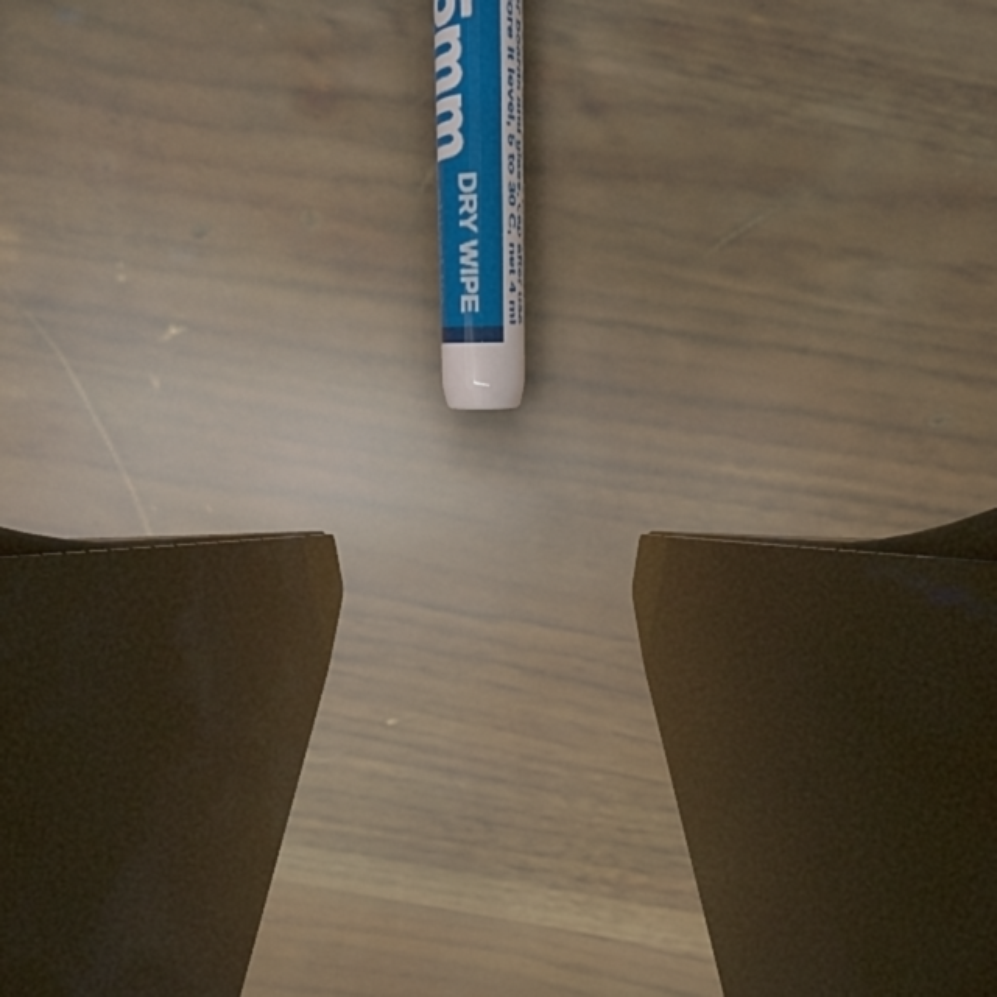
### Does reaching pixel (190, 7) mean moving the hand left or right? Reply in plain English.
For alignment with pixel (190, 7), the direction of travel is left.

### how far left or right do the fingers have to go to be in line with pixel (103, 102)
(Unit: millimeters) Reply in plain English.
The off-center distance of pixel (103, 102) from the gripper centerline is 83 millimetres left.

### would 200 millimetres of forward travel leave the gripper short of pixel (103, 102)
Reply YES or NO.
NO

### In this image, is pixel (167, 134) less than 60 millimetres from the tips of the fingers? Reply YES or NO.
NO

### Teleop check — nudging the hand 300 millimetres forward, would it still be short of pixel (190, 7)? Reply YES or NO.
NO

